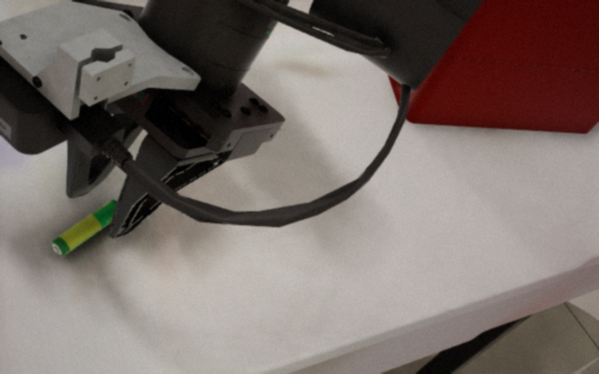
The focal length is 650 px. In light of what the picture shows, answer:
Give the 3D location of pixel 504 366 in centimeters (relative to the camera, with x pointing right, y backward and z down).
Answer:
(39.8, -127.2, 34.9)

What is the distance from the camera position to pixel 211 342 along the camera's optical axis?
1.148 feet

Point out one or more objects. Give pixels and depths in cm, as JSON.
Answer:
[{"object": "yellow-green battery", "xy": [73, 235], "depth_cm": 35.3}]

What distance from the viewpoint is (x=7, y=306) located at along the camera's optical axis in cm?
33.1

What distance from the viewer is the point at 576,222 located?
48.3 centimetres

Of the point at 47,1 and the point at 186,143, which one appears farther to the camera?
the point at 47,1

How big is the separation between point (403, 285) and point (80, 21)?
24.5 cm

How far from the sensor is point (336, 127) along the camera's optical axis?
47.1 centimetres

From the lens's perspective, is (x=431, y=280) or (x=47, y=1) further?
(x=47, y=1)

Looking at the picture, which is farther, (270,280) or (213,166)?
(270,280)

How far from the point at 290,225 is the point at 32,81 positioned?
0.662 feet

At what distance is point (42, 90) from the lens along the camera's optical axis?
0.240m

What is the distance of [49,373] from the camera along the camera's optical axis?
0.318m

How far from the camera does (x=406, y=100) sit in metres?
0.285

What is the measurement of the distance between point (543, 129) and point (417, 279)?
0.201 meters

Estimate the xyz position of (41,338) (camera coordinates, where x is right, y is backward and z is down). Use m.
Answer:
(-0.129, -0.326, 0.076)

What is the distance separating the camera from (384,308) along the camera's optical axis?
15.47 inches

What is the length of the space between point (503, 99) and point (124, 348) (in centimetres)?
32.2
